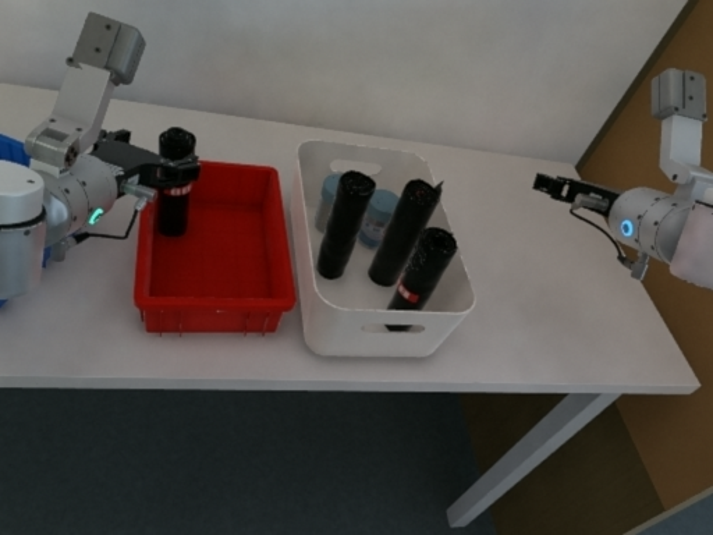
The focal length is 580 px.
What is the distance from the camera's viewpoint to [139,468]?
127.6 centimetres

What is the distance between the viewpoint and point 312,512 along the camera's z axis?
131.2cm

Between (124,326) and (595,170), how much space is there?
3.013ft

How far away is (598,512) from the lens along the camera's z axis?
1068 millimetres

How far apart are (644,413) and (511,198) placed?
429 mm

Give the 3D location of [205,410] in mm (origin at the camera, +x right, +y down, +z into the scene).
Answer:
(-368, 348, 1405)

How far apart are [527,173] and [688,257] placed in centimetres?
67.9

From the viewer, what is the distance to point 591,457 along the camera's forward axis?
1.10 meters

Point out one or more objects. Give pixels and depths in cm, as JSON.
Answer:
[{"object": "red box", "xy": [227, 258], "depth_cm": 76.1}]

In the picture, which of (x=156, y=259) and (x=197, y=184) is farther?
(x=197, y=184)

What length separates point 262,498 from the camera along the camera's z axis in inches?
51.33

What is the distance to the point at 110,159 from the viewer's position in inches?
20.81

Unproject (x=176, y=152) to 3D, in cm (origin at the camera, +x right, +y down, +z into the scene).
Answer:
(-20.5, -13.1, 65.7)

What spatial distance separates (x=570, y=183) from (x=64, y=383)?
1.919 ft

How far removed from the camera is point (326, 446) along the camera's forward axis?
56.13 inches

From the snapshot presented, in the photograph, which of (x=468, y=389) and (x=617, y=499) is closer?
(x=468, y=389)

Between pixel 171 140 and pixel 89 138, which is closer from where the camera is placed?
pixel 89 138

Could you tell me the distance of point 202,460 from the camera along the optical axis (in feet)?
4.34
